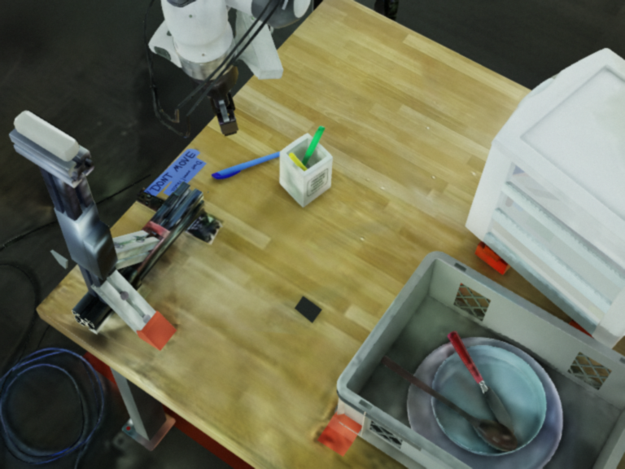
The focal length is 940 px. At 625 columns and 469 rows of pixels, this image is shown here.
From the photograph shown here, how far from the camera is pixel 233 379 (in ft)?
4.952

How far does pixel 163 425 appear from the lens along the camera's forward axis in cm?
224.7

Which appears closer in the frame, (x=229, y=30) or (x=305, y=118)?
(x=229, y=30)

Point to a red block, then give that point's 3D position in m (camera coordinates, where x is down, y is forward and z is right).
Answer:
(491, 260), at (0.044, 1.611, 0.307)

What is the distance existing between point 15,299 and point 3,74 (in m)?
0.759

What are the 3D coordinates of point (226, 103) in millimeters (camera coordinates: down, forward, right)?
(-205, 1466, -134)

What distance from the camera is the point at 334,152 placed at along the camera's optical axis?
1.744 meters

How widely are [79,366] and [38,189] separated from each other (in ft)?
1.808

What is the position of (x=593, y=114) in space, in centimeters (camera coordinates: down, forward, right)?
(-18.1, 142.2, 42.5)

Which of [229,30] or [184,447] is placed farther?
[184,447]

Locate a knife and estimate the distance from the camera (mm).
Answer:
(456,343), 1502 mm

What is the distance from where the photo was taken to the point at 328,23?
75.14 inches

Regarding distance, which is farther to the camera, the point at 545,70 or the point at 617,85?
the point at 545,70

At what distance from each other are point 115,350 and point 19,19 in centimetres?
171.9

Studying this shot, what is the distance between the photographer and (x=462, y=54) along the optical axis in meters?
2.876

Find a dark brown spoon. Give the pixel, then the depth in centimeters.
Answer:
[482, 428], 146.0 centimeters

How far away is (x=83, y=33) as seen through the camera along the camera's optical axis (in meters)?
2.880

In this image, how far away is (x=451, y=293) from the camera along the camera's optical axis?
1.547 metres

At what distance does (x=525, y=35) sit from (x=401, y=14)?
389 millimetres

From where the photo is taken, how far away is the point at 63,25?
289.5 cm
